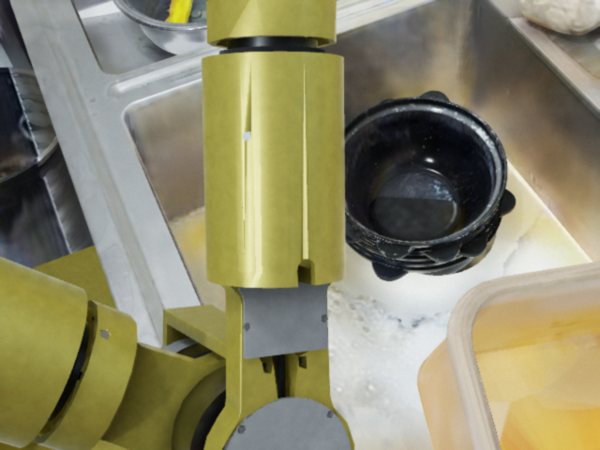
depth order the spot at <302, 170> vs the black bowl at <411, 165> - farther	The black bowl at <411, 165>
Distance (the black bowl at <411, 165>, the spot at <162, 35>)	45.2 cm
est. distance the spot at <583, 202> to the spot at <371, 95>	26.9 cm
